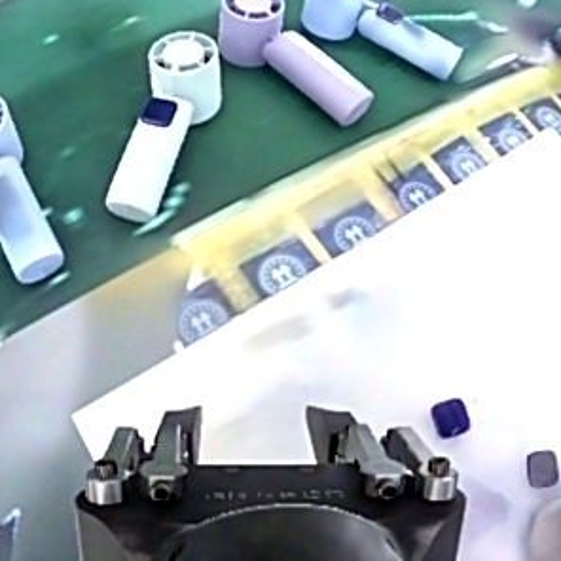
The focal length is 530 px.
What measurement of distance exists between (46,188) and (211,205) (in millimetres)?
130

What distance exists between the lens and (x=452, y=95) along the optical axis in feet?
1.481

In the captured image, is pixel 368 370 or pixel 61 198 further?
pixel 61 198

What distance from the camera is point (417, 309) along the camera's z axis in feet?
1.157

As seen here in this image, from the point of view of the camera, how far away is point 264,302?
1.139ft

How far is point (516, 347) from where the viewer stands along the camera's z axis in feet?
1.134

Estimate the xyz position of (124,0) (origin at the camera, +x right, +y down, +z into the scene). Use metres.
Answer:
(-0.158, -0.292, 0.486)

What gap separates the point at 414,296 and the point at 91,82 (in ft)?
1.069

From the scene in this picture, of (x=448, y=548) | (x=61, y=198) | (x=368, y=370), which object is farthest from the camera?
(x=61, y=198)

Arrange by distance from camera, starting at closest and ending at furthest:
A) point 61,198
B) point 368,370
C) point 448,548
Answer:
1. point 448,548
2. point 368,370
3. point 61,198

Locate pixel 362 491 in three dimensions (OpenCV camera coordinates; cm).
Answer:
(2.0, 5.0, 11.8)

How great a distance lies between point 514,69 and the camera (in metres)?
0.480

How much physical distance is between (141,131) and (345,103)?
15.7 cm

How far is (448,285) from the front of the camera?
363 millimetres

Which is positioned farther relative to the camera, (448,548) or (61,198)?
(61,198)

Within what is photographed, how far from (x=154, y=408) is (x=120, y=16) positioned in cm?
39.0

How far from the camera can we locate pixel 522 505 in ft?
0.980

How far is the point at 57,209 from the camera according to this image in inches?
14.59

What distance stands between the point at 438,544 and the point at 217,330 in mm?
245

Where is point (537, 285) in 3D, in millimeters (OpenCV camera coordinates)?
(193, 3, 369)

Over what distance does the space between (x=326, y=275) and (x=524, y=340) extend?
0.148 m

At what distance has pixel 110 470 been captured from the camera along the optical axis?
10.8cm
